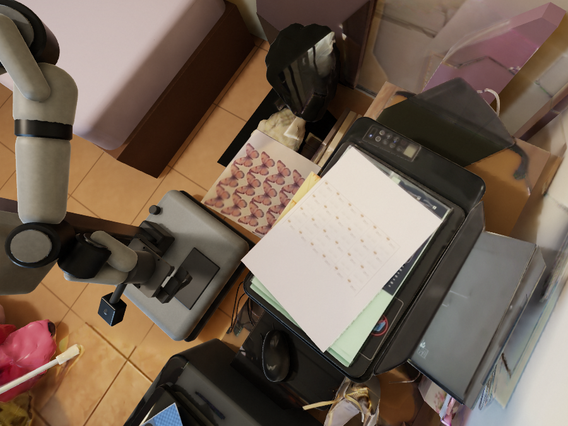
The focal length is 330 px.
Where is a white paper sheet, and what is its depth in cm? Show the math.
Position in the image: (337, 272)
Endpoints: (282, 306), (395, 183)
Span in pixels = √((395 - 282)² + (306 - 183)²) = 167 px
Actual span ≈ 29.3 cm
Depth = focal length × actual span / span in pixels = 330 × 29.3 / 167 = 57.9 cm
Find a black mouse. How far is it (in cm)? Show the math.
Position in the image: (275, 373)
Endpoints: (262, 355), (288, 355)
Span in pixels = 288 - 262 = 26 px
Actual span ≈ 4.9 cm
Depth = focal length × actual span / span in pixels = 330 × 4.9 / 26 = 62.2 cm
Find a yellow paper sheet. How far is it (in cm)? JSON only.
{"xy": [313, 177], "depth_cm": 62.1}
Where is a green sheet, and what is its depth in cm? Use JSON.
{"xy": [361, 331], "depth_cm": 53.4}
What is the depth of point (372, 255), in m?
0.561
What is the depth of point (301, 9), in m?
1.329
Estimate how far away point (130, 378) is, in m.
1.454
